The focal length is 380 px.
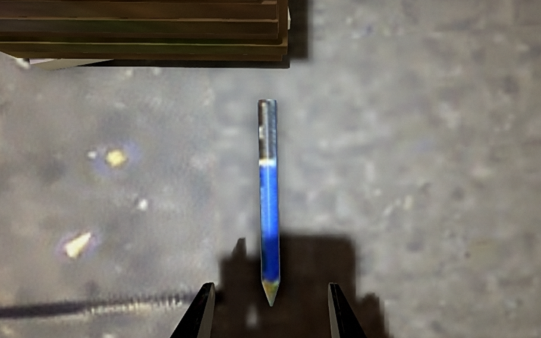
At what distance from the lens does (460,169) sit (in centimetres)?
17.0

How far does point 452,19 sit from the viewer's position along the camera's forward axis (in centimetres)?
16.9

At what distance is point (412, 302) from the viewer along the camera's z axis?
17.2 cm

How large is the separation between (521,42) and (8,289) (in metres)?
0.261

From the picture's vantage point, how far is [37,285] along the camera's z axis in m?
0.176

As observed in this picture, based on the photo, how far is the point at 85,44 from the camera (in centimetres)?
13.9

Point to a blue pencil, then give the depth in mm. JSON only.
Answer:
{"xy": [267, 202], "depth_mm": 164}

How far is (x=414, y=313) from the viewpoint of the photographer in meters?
0.172

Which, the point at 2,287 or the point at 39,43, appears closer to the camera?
the point at 39,43

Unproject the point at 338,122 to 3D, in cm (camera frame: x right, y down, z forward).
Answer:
(3.1, -2.1, 17.1)

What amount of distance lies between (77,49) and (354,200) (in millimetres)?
130

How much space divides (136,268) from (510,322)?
17.4cm

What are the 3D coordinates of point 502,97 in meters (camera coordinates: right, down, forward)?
(0.107, -0.033, 0.169)

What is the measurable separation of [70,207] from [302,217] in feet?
0.348

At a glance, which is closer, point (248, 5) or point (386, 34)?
point (248, 5)

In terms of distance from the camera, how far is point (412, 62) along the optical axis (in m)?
0.170

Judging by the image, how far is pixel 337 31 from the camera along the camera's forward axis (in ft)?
0.560
